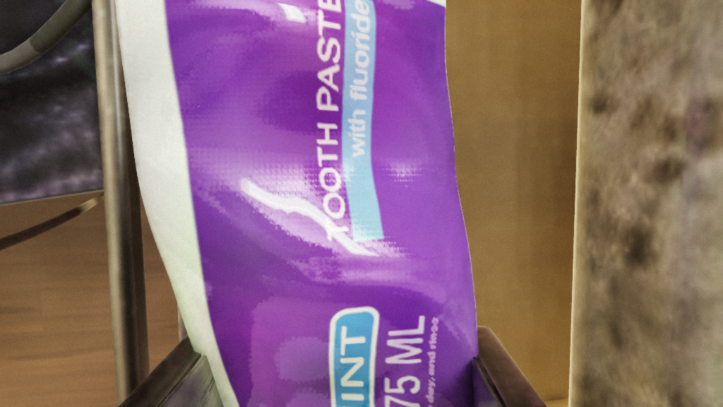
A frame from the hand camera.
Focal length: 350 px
Along the camera's viewing axis, the spot at pixel (459, 153) is 204 mm out.
The spot at pixel (674, 322) sits 54 mm from the camera.
The camera's distance to the spot at pixel (648, 331) comes out to 58 mm.
Looking at the spot at pixel (570, 10) and the spot at pixel (128, 391), the one further back is the spot at pixel (570, 10).
Along the camera's viewing axis, the spot at pixel (530, 128) is 210 mm out.
Measured in 3D, the distance from the spot at pixel (530, 128) to the spot at pixel (459, 153) is 47 mm.
In camera coordinates, the spot at pixel (474, 401) has a depth of 61 mm.
